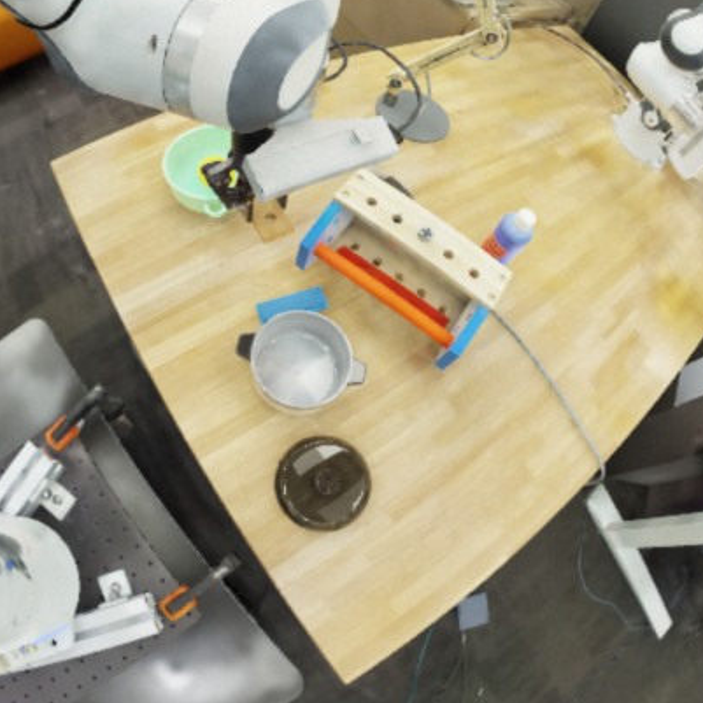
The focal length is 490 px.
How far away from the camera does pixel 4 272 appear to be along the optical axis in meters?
1.318

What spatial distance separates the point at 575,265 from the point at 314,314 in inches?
20.47

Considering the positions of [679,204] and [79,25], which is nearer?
[79,25]

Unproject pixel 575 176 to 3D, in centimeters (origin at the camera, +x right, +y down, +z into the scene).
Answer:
(48.3, -36.9, 91.7)

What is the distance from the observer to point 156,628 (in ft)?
1.423

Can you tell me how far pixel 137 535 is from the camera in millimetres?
507

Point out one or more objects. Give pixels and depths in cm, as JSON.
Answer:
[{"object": "brown wooden strip", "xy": [270, 234], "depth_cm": 53.7}, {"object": "black pot lid", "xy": [326, 493], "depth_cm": 55.6}, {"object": "grey pot", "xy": [307, 360], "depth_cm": 64.1}]

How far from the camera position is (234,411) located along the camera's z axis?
59.9cm

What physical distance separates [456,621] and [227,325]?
115.2cm

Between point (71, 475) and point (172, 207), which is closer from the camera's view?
point (71, 475)

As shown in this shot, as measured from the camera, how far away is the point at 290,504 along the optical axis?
56.1cm

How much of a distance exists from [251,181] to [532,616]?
1.523 metres

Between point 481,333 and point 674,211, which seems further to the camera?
point 674,211

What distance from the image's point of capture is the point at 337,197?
60.0cm

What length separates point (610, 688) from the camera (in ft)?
4.212

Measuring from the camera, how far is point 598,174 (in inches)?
37.11

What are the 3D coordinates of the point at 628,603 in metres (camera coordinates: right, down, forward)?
(1.025, 0.899, 1.406)

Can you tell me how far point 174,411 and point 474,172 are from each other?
2.168 feet
